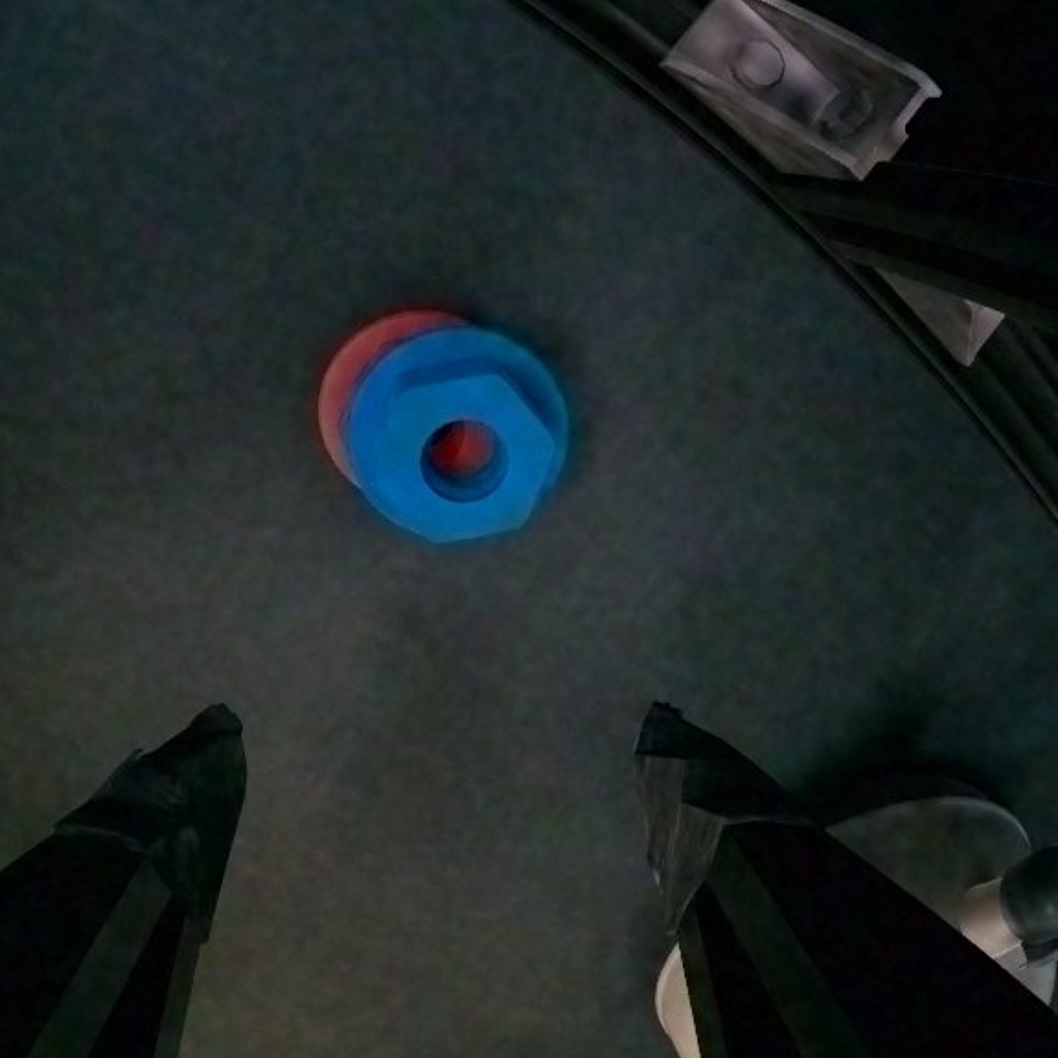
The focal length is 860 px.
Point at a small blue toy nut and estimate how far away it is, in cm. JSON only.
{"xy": [486, 387], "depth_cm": 11.4}
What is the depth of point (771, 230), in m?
0.138
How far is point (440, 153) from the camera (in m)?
0.131
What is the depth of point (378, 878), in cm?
21.6
